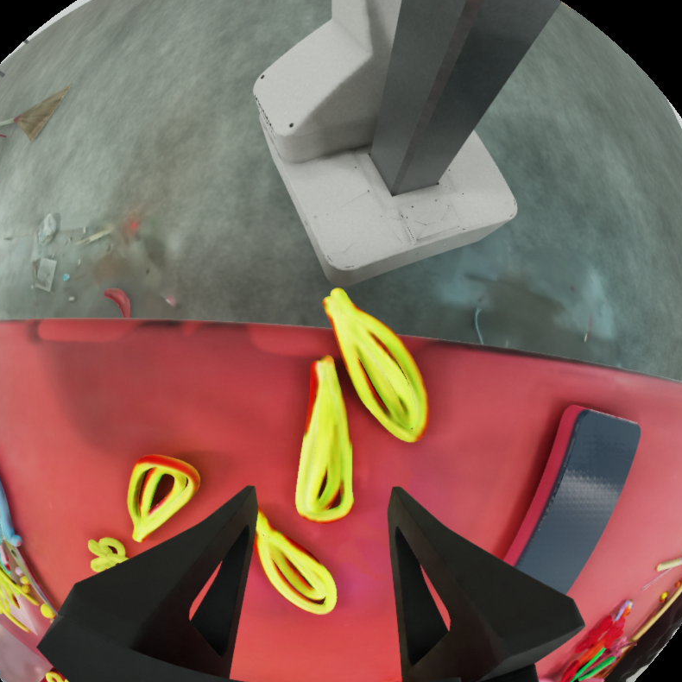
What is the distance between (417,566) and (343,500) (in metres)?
0.054

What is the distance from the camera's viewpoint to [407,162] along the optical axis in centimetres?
47.6

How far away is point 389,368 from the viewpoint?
4.79 inches

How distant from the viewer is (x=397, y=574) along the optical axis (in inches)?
3.02

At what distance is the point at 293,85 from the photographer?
17.83 inches

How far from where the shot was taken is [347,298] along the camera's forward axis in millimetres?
124

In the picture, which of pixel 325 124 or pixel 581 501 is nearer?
pixel 581 501

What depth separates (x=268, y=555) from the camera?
12.3cm

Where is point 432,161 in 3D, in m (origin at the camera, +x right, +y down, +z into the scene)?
(0.175, -0.337, 0.490)

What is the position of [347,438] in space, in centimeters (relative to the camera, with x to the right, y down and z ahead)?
(0.3, 4.1, 12.5)

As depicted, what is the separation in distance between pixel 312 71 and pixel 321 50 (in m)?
0.055

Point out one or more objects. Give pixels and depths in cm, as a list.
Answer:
- yellow loop petal [322,421]: 12.2 cm
- dark rectangular block [609,446]: 12.0 cm

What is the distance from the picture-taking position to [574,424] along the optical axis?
0.122m

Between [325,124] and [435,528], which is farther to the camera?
[325,124]

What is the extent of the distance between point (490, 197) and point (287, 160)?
1.540 feet

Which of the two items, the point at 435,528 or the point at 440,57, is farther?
the point at 440,57

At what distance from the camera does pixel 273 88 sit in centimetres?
47.3

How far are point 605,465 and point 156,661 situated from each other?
0.209 meters
